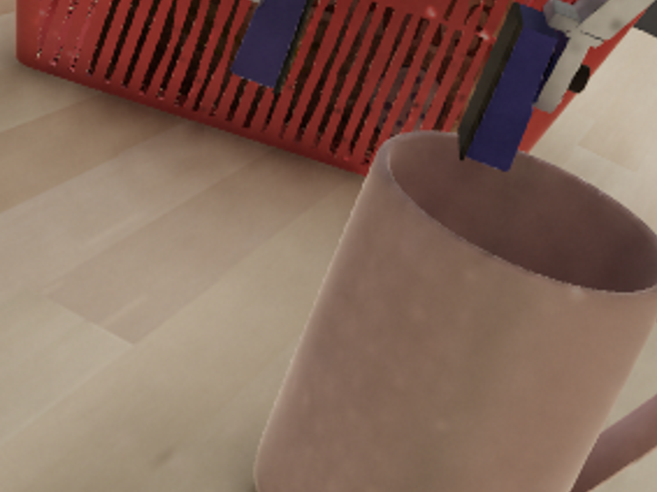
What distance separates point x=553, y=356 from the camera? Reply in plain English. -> I'd estimate 28.5 centimetres.
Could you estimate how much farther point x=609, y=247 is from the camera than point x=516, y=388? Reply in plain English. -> By about 4.8 centimetres.
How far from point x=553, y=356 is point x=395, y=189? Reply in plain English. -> Straight line: 5.1 centimetres.
